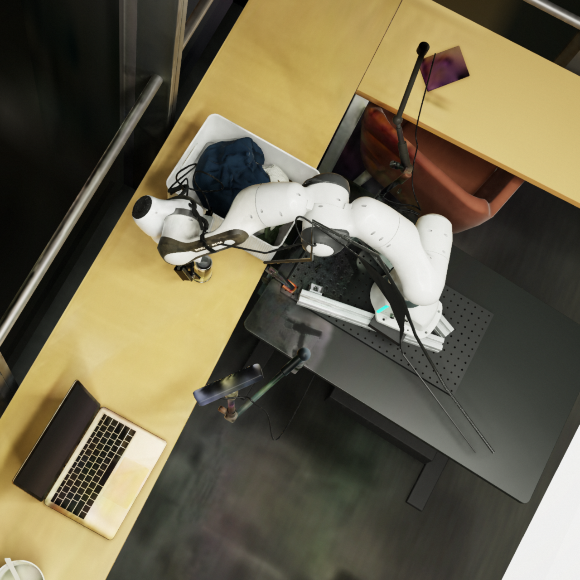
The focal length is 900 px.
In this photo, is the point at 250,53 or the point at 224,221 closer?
the point at 224,221

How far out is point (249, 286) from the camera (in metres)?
2.717

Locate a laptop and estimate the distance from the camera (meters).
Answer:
(108,492), 2.453 meters

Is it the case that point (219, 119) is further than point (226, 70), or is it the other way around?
point (226, 70)

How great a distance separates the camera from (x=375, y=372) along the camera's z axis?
2.696 metres

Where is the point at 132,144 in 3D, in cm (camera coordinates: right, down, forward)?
(-55.6, -51.3, 317.2)

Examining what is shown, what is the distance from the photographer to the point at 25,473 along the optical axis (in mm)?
2275

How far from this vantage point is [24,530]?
7.867 ft

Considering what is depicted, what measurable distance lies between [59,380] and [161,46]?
98.0 cm

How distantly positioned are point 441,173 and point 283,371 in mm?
945

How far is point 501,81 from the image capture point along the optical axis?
10.181 feet

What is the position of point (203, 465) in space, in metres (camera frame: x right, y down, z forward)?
(-0.315, 0.638, 3.271)

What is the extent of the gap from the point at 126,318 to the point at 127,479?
46.2 centimetres

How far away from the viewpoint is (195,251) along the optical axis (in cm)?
229.9

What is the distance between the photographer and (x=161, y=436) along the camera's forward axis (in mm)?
2536

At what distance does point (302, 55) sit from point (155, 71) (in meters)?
0.567

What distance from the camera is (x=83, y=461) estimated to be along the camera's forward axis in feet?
8.094

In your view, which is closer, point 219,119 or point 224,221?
point 224,221
